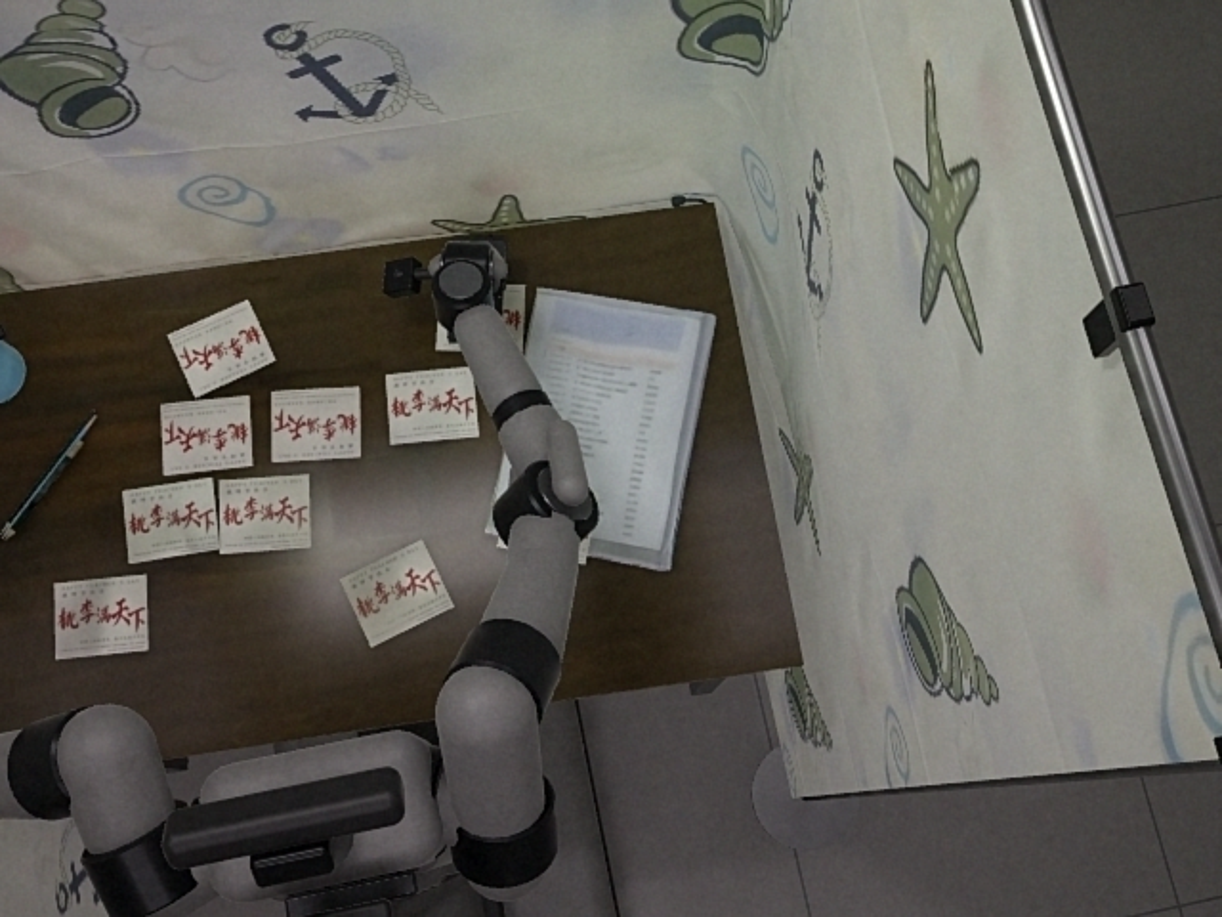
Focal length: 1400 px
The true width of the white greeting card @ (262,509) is 0.11 m.
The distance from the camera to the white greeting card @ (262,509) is 1.68 m.
